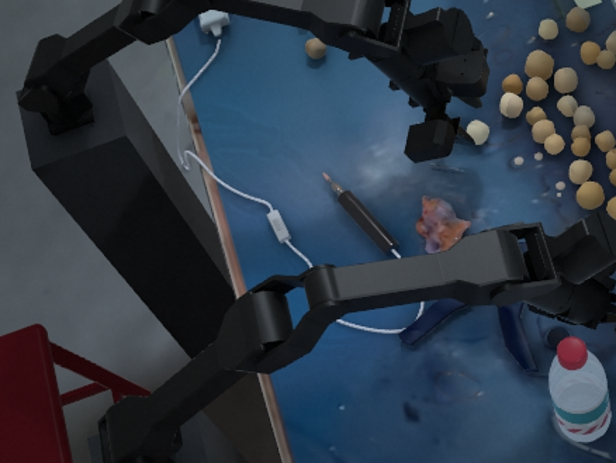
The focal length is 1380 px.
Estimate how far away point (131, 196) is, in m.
2.055
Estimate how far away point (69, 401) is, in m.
2.492
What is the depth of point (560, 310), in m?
1.514
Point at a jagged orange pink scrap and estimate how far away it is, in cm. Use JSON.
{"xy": [439, 218], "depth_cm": 176.9}
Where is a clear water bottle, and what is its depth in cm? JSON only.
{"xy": [587, 406], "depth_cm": 150.9}
